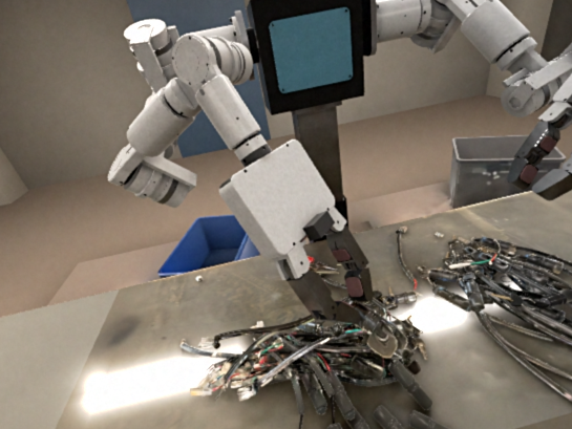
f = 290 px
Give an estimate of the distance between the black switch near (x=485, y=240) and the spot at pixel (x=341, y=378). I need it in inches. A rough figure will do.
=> 20 in
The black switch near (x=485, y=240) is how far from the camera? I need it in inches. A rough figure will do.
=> 28 in
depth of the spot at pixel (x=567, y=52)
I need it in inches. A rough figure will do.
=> 27 in
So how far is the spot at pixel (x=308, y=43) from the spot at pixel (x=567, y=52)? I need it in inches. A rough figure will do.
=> 24 in
